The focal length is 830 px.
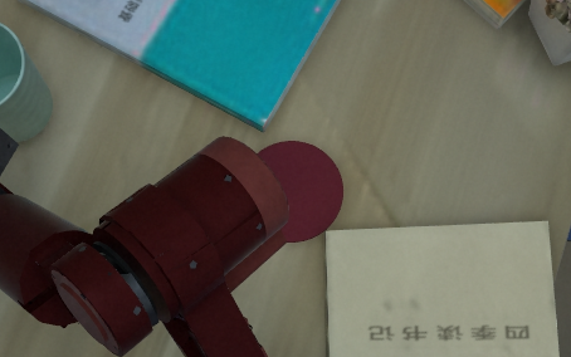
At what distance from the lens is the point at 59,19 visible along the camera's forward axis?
2.423 ft

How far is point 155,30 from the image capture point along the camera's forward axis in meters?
0.730

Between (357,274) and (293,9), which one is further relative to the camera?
(293,9)

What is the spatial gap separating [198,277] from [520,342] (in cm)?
39.0

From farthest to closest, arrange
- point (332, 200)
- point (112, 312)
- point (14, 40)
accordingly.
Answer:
point (332, 200) → point (14, 40) → point (112, 312)

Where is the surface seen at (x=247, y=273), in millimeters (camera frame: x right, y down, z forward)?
(-19, 46, 403)

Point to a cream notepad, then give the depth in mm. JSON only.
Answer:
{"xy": [476, 317], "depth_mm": 670}

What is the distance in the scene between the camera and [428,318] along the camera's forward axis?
670 mm

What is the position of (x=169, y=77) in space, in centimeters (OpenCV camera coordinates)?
(-10.1, -8.8, 72.1)

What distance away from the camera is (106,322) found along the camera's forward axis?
34.0cm

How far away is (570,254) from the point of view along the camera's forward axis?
97.8 centimetres

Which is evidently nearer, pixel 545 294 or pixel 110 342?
pixel 110 342

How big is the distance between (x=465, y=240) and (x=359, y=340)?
0.396 feet

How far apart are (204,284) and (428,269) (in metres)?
0.351

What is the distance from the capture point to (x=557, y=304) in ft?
3.163

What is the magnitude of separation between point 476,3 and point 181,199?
461 mm

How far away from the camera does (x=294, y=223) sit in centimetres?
70.3

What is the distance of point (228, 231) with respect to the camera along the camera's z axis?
369 millimetres
